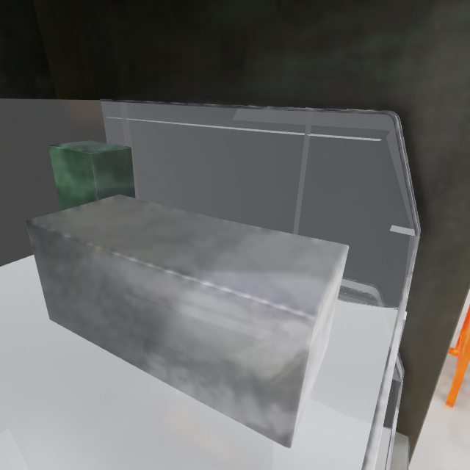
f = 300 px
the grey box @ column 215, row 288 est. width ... 85 millimetres
